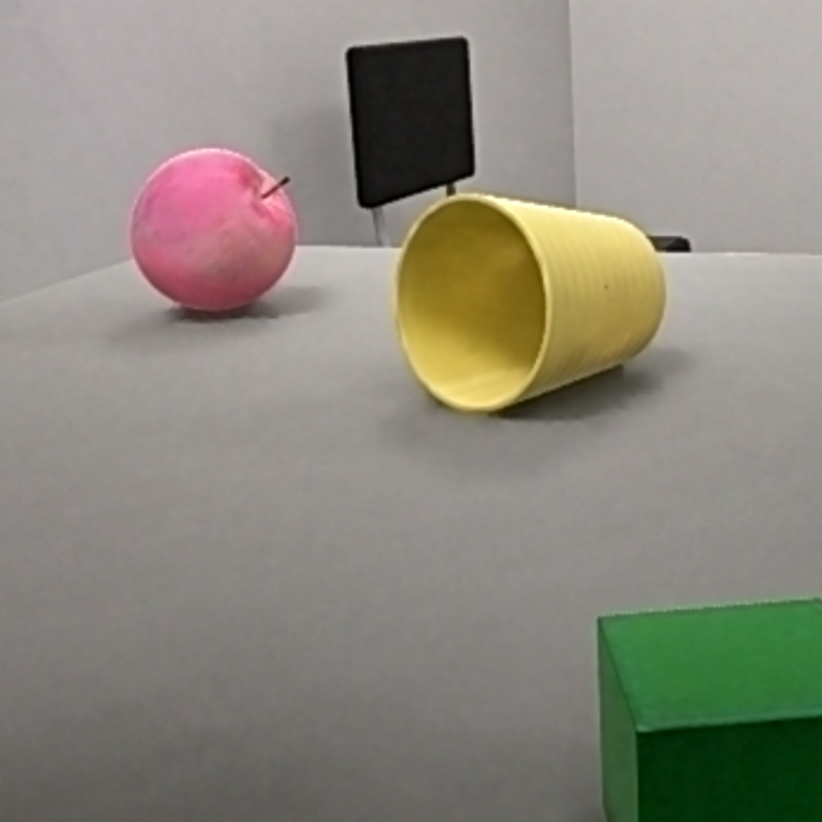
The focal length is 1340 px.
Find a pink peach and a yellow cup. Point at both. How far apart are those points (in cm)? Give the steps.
Pink peach: at (235, 235), depth ≈ 62.5 cm
Yellow cup: at (478, 336), depth ≈ 51.6 cm
Gap in the image plane ≈ 12.7 cm
Depth gap = 62.5 - 51.6 = 10.9 cm
Total distance = √(gap in the image plane² + depth gap²) = √(12.7² + 10.9²) = 16.7 cm
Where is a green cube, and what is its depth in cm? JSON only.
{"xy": [787, 733], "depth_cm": 19.4}
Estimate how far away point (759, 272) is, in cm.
69.3
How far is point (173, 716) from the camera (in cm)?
28.0
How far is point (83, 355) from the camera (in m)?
0.594
